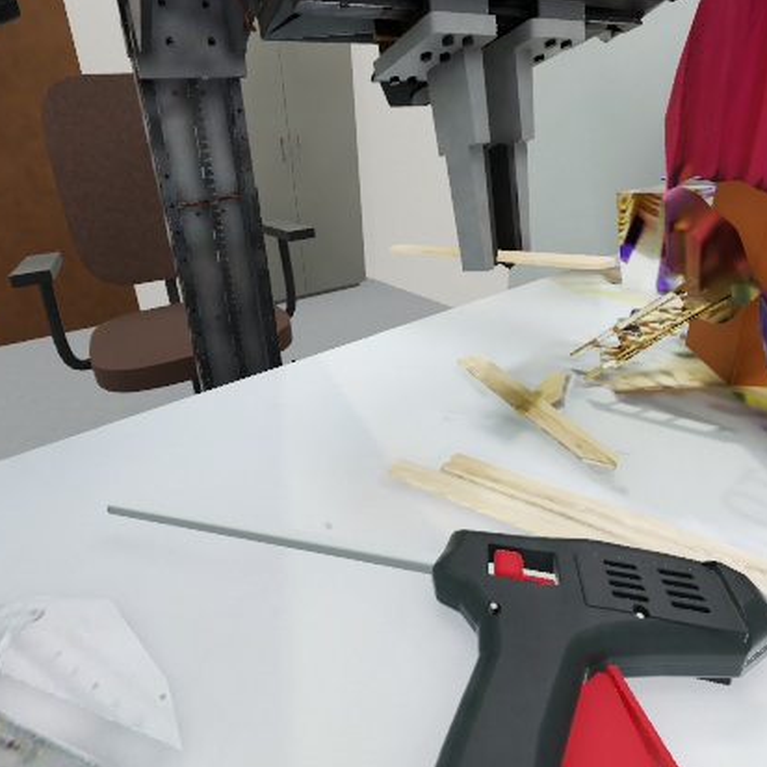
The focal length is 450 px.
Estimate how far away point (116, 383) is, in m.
0.946
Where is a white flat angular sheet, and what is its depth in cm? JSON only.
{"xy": [93, 650], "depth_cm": 15.3}
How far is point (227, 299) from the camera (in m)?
0.727
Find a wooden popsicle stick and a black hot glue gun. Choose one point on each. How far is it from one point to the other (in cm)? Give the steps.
Wooden popsicle stick: at (507, 255), depth ≈ 17.1 cm
Black hot glue gun: at (550, 689), depth ≈ 11.5 cm
Gap in the image plane ≈ 12.0 cm
Depth gap = 17.1 - 11.5 = 5.6 cm
Distance = √(gap in the image plane² + depth gap²) = √(12.0² + 5.6²) = 13.2 cm
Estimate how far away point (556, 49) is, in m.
0.169
